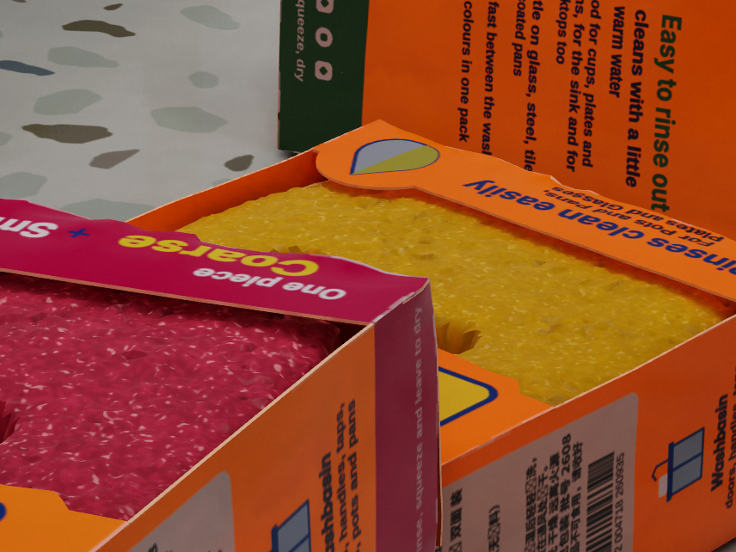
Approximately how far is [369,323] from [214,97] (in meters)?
0.32

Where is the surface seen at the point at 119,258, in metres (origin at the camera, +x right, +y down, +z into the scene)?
(-0.032, -0.002, 0.368)

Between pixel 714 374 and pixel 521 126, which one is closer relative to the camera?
pixel 714 374

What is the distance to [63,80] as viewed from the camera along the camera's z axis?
677mm

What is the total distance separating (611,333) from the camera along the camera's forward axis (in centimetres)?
45.0

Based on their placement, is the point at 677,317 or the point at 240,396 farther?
the point at 677,317

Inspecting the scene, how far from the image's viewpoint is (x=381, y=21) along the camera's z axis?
607mm

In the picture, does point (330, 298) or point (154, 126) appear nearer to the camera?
point (330, 298)

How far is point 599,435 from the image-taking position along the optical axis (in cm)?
43.0

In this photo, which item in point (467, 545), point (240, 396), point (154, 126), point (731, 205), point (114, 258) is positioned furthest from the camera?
point (154, 126)

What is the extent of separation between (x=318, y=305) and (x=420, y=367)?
0.02 meters

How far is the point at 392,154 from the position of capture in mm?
513

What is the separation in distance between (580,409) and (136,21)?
0.32 metres

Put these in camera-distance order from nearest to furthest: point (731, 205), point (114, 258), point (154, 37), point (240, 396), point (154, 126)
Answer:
1. point (240, 396)
2. point (114, 258)
3. point (731, 205)
4. point (154, 126)
5. point (154, 37)

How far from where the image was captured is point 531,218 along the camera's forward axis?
1.594ft

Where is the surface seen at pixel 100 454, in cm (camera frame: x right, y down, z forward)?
(-3.1, 2.0, 32.3)

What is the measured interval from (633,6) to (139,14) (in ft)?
0.61

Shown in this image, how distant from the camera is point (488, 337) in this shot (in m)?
0.45

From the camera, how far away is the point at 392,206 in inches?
19.57

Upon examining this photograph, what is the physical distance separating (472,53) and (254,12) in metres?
0.14

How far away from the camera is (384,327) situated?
0.35 m

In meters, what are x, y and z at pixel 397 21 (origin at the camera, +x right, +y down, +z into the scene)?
(0.006, -0.054, 0.605)

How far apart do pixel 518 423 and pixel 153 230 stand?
0.329 feet
